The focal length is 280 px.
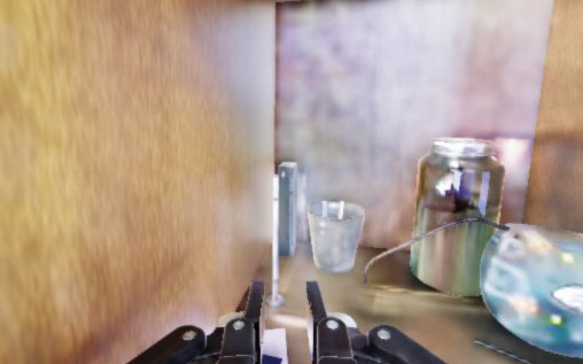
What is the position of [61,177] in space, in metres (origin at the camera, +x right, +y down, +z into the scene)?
(-0.082, -0.003, 0.098)

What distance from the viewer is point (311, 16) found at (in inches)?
14.43

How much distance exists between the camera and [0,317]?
0.085m

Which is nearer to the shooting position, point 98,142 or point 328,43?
point 98,142

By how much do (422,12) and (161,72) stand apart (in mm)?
349

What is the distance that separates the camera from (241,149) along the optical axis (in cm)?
27.9

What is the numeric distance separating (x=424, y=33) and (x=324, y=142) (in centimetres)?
19.0

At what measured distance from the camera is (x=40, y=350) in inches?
3.90

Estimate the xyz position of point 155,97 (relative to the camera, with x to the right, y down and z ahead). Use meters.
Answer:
(-0.072, -0.046, 0.143)

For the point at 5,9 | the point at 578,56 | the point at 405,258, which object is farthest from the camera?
the point at 405,258

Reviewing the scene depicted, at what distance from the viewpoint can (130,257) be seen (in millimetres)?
137

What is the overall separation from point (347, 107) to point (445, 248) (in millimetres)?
210

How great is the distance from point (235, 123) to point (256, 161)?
0.080 metres

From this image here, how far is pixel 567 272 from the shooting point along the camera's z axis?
0.228 m

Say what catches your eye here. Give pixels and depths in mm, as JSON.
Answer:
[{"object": "drinking glass", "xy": [341, 226], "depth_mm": 334}, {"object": "rounded container", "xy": [554, 306], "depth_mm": 233}, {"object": "thin white stick", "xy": [274, 301], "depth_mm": 306}]

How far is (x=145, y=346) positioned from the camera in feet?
0.510

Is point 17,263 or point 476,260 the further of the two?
point 476,260

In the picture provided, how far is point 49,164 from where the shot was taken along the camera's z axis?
93mm
